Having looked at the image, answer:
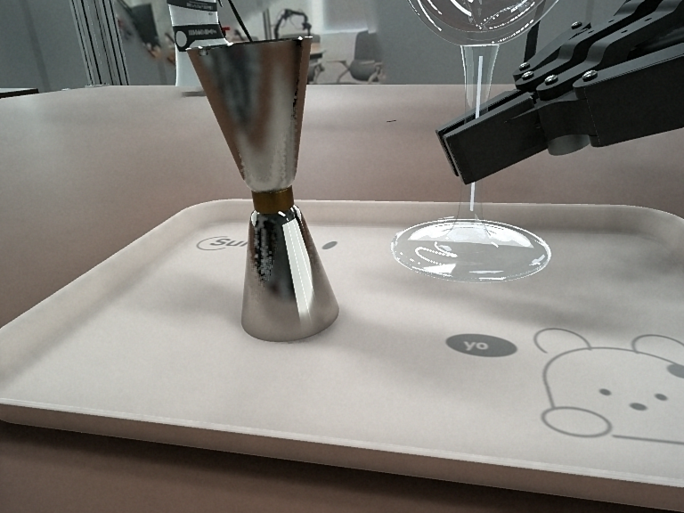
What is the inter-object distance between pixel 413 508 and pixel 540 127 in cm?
14.6

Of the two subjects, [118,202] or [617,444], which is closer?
[617,444]

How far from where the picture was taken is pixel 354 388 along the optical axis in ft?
0.61

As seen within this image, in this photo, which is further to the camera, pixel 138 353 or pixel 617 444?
pixel 138 353

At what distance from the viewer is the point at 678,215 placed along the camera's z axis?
340 mm

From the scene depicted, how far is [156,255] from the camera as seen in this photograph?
0.30 meters

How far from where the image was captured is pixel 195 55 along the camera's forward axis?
0.580 ft

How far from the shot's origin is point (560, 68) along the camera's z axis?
21.3cm

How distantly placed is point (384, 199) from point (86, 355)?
0.25 metres

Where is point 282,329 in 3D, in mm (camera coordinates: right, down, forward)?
(-25, 31, 215)

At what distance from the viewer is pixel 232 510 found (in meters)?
0.15

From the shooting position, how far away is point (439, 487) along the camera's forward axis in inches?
5.88

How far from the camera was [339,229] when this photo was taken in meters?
0.34

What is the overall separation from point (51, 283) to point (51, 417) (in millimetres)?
148

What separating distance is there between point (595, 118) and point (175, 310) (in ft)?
0.65

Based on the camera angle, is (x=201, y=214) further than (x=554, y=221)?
Yes

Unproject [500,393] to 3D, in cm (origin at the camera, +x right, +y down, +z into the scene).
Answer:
(5.6, 4.8, 18.0)

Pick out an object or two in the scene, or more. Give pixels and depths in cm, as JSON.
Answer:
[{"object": "metal jigger", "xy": [252, 97], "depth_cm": 17.9}, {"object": "clear wine glass", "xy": [498, 250], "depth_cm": 22.2}]
